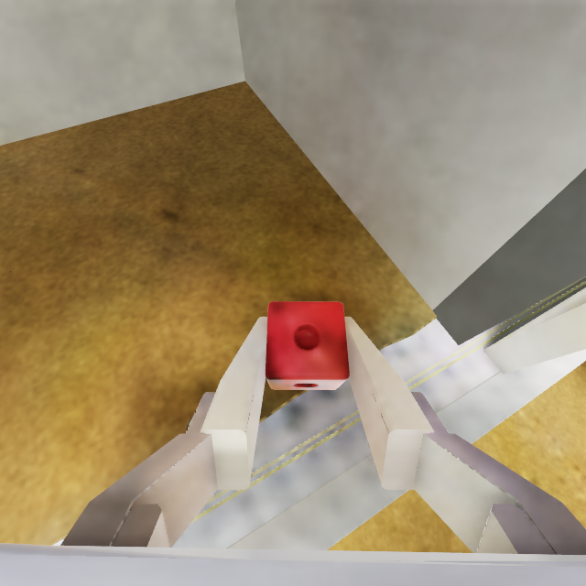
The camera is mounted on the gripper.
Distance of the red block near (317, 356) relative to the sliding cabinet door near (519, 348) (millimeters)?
104 mm

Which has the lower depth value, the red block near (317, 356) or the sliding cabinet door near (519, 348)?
the red block

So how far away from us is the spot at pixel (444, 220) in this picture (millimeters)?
134 mm

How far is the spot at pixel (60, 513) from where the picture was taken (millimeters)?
124 mm

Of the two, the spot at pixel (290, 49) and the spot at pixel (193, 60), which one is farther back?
the spot at pixel (193, 60)

